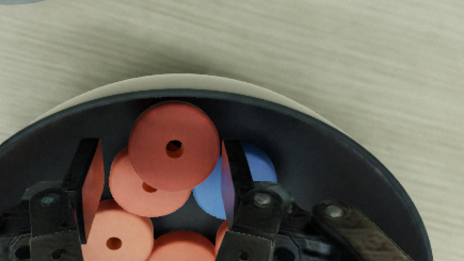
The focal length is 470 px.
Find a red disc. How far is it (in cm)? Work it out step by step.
Position in the image: (168, 175)
Edge pixels: (128, 145), (219, 145)
Span in the image = 219 - 128 = 91 px
Actual span ≈ 3.6 cm
Distance = focal length · actual span / span in the image = 470 · 3.6 / 91 = 18.6 cm
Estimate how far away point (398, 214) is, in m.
0.160
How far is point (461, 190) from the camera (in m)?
0.219
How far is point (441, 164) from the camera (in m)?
0.213
